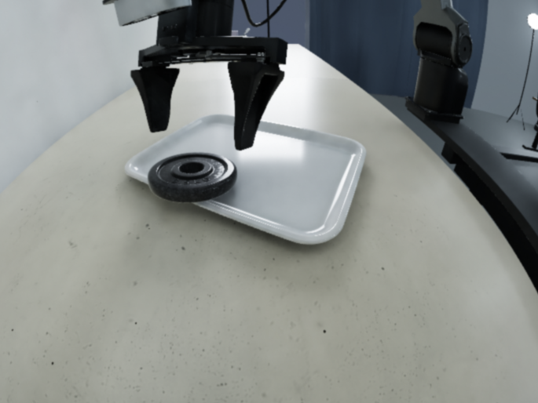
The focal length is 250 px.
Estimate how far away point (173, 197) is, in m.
0.213
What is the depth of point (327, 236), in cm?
18.3
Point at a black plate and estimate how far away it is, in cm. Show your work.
Position in the image: (192, 178)
Opposite edges: (147, 177), (236, 177)
Size in the image = 236 - 147 = 89 px
True size: about 8.7 cm
Distance from the camera = focal length * true size / size in the image = 250 * 8.7 / 89 = 24.4 cm
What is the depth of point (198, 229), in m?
0.216
